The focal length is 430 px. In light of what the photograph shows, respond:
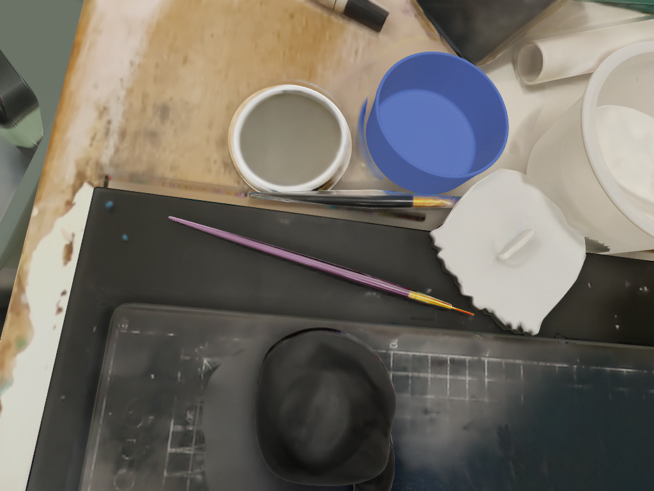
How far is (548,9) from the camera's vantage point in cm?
25.9

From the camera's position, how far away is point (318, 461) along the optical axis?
0.170 meters

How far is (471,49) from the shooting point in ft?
0.920

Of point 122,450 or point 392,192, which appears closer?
point 122,450

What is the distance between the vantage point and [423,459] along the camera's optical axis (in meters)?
0.208

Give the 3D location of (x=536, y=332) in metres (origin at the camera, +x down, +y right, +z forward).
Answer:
(0.047, 0.112, 0.227)

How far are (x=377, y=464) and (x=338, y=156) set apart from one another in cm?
16.5

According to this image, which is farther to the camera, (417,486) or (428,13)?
(428,13)

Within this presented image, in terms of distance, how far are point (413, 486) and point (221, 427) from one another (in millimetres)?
96

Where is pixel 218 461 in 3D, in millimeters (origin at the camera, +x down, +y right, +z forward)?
(98, -49, 194)

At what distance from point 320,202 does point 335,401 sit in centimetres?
11.4

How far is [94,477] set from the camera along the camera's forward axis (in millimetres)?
185

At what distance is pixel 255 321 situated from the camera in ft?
0.687

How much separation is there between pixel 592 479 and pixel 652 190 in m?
0.161

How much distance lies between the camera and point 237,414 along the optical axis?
19.9 cm

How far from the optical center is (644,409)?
230 millimetres

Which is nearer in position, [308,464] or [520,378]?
[308,464]
